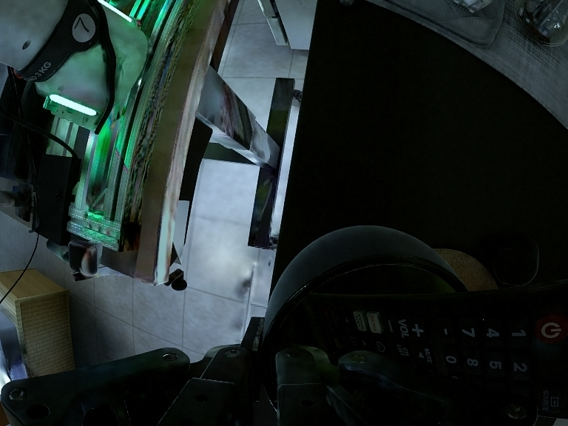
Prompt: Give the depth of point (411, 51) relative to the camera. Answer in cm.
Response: Around 27.3 cm

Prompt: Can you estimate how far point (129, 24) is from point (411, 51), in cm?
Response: Around 37.4 cm

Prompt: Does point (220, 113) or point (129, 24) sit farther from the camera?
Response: Point (220, 113)

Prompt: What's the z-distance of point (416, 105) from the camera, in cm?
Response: Around 27.2 cm

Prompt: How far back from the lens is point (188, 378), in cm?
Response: Around 6.9 cm

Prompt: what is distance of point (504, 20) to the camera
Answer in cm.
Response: Around 24.0 cm

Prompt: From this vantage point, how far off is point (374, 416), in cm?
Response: Around 2.7 cm

